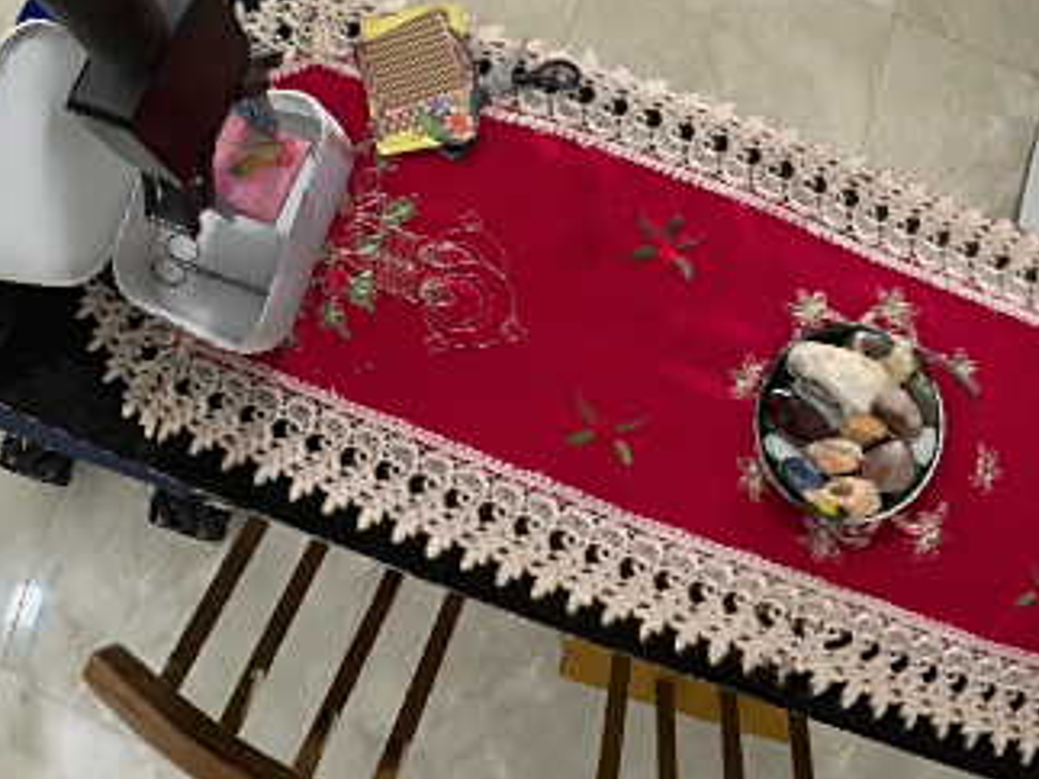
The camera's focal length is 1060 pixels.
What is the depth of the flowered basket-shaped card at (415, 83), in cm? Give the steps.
Real size ≈ 8.3 cm
Endpoints: (370, 96), (475, 68)
Size in the image = √((475 - 370)² + (96 - 68)²) = 109 px
Distance = focal length · real size / size in the image = 1060 · 8.3 / 109 = 80.7 cm
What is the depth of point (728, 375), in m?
0.745
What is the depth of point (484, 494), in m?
0.750
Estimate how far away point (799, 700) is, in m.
0.712
